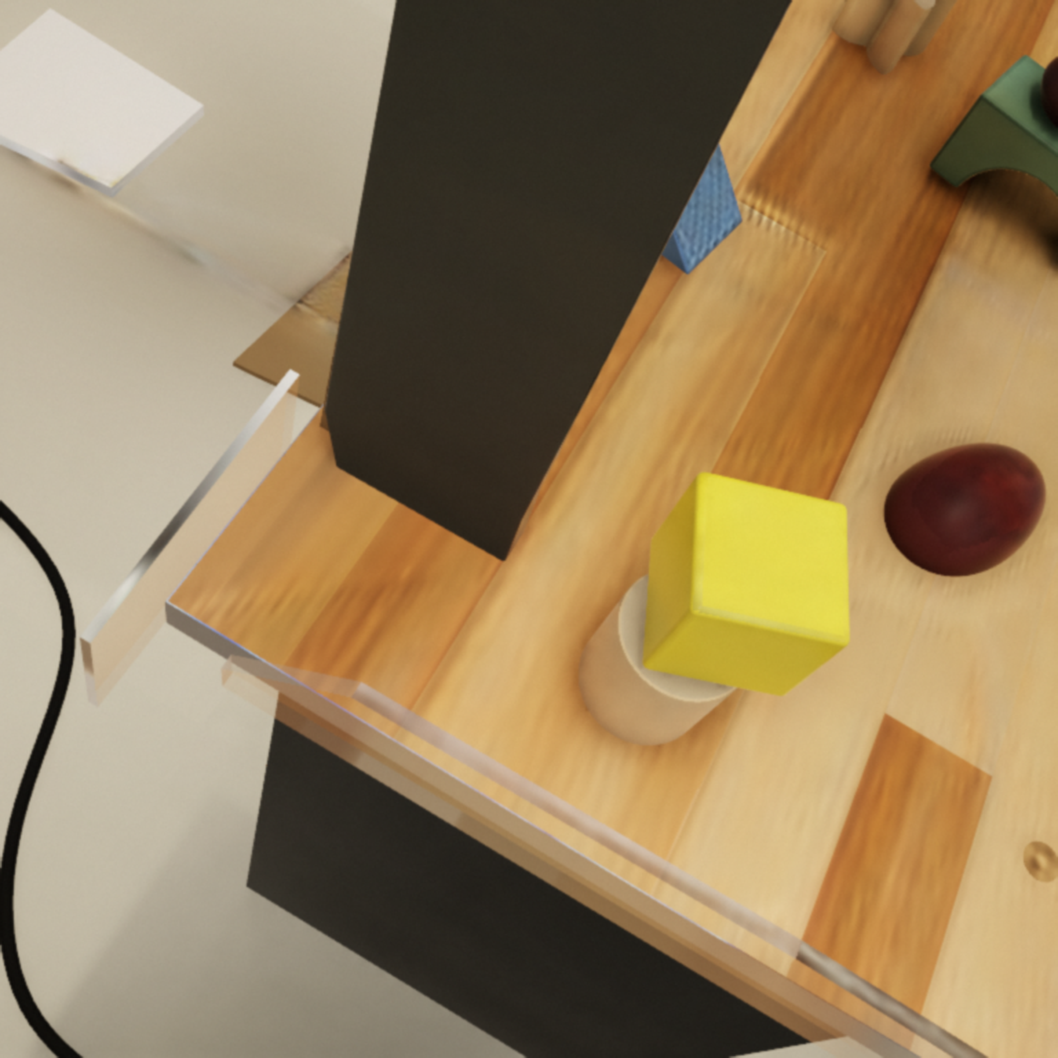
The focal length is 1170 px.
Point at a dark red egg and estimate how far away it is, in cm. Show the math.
Pixel: (951, 520)
Edge pixels: (939, 452), (996, 566)
Apparent size = sqrt((996 - 939)^2 + (566 - 452)^2) = 127 px
Physical size: about 3.2 cm
Depth = focal length * physical size / apparent size = 1170 * 3.2 / 127 = 29.5 cm
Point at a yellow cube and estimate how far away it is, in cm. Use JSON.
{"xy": [712, 562], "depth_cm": 20.5}
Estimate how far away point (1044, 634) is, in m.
0.29
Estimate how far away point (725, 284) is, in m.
0.32
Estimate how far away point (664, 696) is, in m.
0.23
